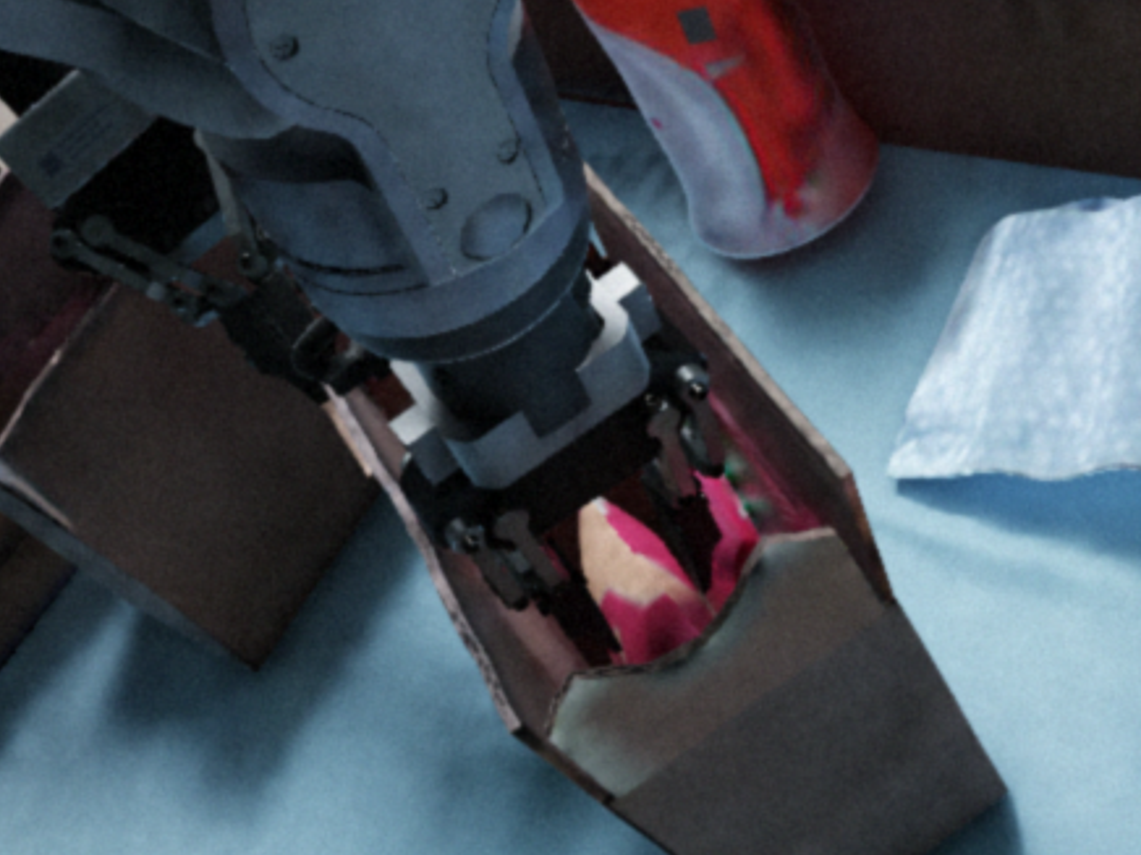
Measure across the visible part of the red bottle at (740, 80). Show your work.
True size ≈ 8.4 cm
Endpoints: (649, 127), (816, 41)
Size in the image = √((816 - 649)² + (127 - 41)²) = 188 px
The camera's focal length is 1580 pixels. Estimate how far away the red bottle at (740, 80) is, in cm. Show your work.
Depth = focal length × true size / size in the image = 1580 × 8.4 / 188 = 70.6 cm
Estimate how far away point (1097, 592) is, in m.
0.603
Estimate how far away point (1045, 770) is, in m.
0.574
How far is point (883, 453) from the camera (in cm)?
68.3
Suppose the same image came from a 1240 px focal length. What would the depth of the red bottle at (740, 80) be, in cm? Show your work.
Depth = focal length × true size / size in the image = 1240 × 8.4 / 188 = 55.4 cm
